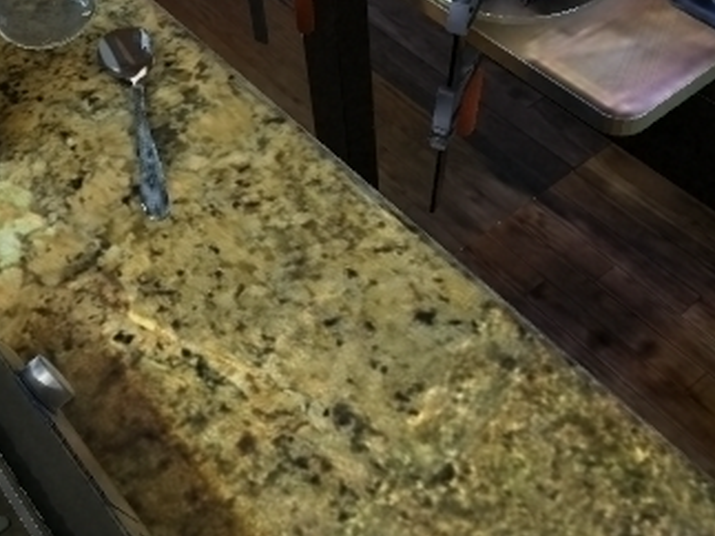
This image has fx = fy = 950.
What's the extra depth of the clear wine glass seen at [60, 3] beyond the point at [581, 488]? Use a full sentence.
In this image, the clear wine glass seen at [60, 3] is behind the point at [581, 488] by roughly 0.205 metres.

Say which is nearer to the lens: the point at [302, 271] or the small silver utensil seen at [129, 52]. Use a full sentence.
Between the point at [302, 271] and the small silver utensil seen at [129, 52], the one more in the foreground is the point at [302, 271].

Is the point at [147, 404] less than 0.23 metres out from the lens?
no

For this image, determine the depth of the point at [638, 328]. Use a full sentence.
In this image, the depth of the point at [638, 328] is roughly 1.630 metres.

